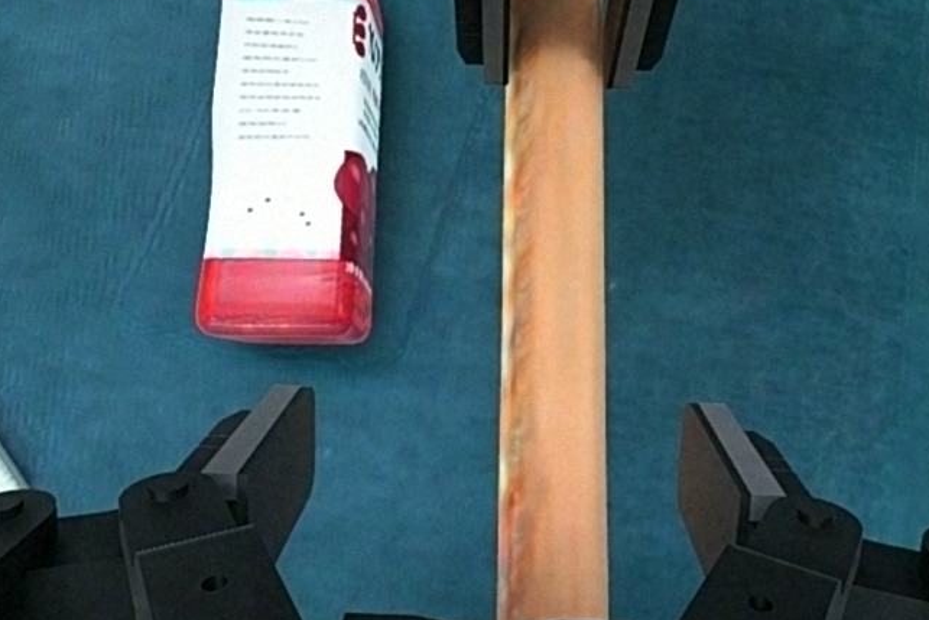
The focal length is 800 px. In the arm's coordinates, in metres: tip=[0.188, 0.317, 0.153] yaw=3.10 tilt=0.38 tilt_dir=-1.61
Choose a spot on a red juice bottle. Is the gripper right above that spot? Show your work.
Red juice bottle: pixel (291, 195)
Where the gripper would land: (502, 412)
Error right in the picture ≈ -0.082 m
Error up in the picture ≈ 0.078 m
Picture right, in the arm's axes = (cos(yaw), sin(yaw)) = (cos(3.10), sin(3.10)) = (-0.999, 0.042)
Picture up, in the arm's axes = (-sin(yaw), cos(yaw)) = (-0.042, -0.999)
Move = error right * picture right + error up * picture up = -0.082 * (-0.999, 0.042) + 0.078 * (-0.042, -0.999) = (0.079, -0.081) m
Target = tip + move = (0.188, 0.317) + (0.079, -0.081) = (0.267, 0.236) m
Length of the move = sqrt(0.079^2 + (-0.081)^2) = 0.113 m
Lined up (within 0.02 m)? 0.113 >= 0.02, so no
